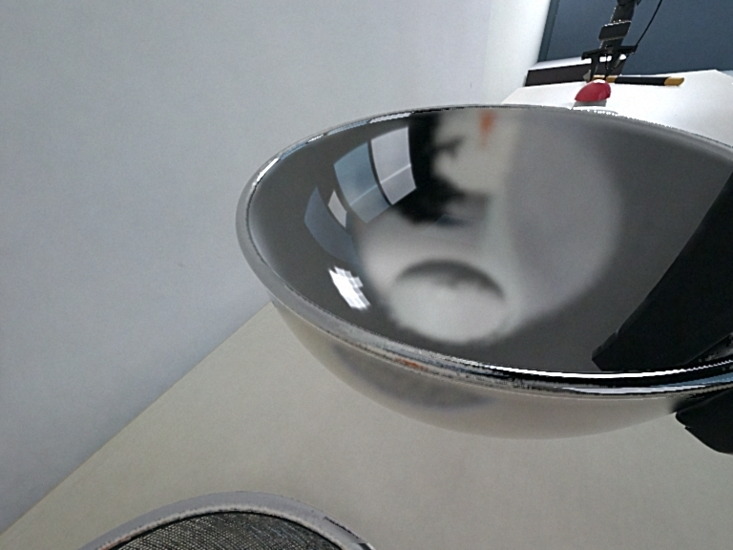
The silver mesh strainer bowl @ (312, 517) has a depth from the camera of 3.9 inches.
The point at (265, 62) has a depth from the camera of 9.5 inches.
The point at (138, 279) has a depth from the camera of 7.9 inches.
The point at (721, 146) has a depth from the camera of 2.7 inches.
The point at (143, 114) has a depth from the camera of 7.1 inches.
The point at (233, 304) has a depth from the camera of 10.8 inches.
The distance from the point at (233, 304) to the silver mesh strainer bowl @ (312, 517) is 8.7 inches.
